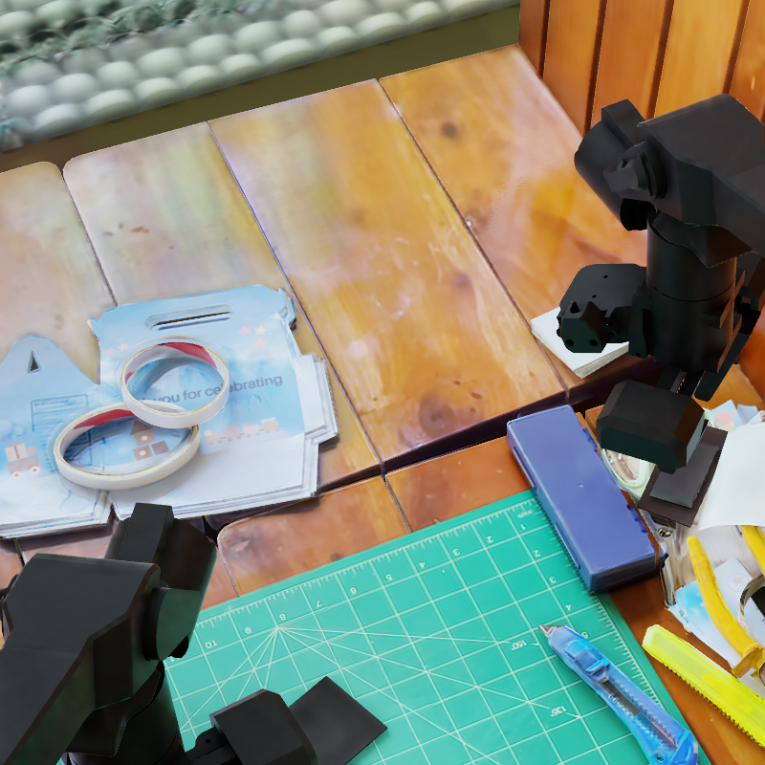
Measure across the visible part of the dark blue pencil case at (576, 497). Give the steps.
Actual size: about 5.2 cm
Edge pixels: (548, 513), (612, 478)
Size in pixels = sqrt((612 - 548)^2 + (513 - 478)^2) = 73 px
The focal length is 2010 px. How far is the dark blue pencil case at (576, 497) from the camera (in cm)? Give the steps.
Distance = focal length * actual size / size in pixels = 2010 * 5.2 / 73 = 143.2 cm
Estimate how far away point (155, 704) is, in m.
1.002
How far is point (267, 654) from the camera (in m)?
1.331
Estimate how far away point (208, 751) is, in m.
1.113
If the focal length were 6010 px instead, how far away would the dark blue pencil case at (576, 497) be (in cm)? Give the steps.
Distance = focal length * actual size / size in pixels = 6010 * 5.2 / 73 = 428.1 cm
